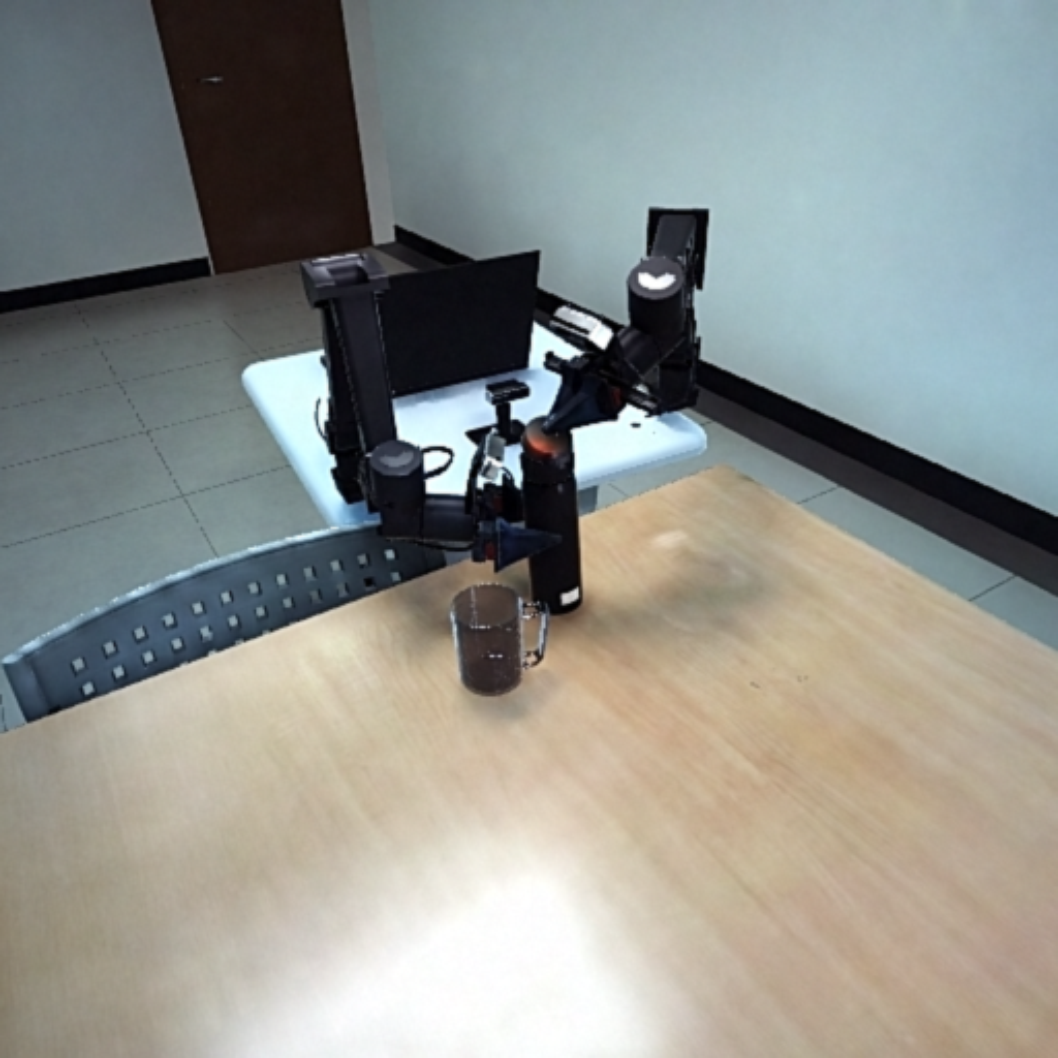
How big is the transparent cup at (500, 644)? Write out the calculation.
Actual size ≈ 11.8 cm
Endpoints: (500, 585), (500, 693)
Size in pixels = 693 − 585 = 108 px
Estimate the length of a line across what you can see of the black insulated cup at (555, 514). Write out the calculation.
Actual size ≈ 6.4 cm
Endpoints: (522, 517), (578, 513)
Size in pixels = √((578 − 522)² + (517 − 513)²) = 56 px
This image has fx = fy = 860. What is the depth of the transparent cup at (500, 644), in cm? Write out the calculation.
Distance from the camera = focal length × actual size / size in pixels = 860 × 11.8 / 108 = 94.0 cm
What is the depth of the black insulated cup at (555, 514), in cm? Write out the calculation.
Distance from the camera = focal length × actual size / size in pixels = 860 × 6.4 / 56 = 98.3 cm
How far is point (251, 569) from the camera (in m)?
1.083
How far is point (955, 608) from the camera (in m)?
1.039
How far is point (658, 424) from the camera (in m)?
1.587
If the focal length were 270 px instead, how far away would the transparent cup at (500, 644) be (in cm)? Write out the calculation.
Distance from the camera = focal length × actual size / size in pixels = 270 × 11.8 / 108 = 29.5 cm
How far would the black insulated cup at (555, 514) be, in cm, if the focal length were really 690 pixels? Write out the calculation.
Distance from the camera = focal length × actual size / size in pixels = 690 × 6.4 / 56 = 78.9 cm
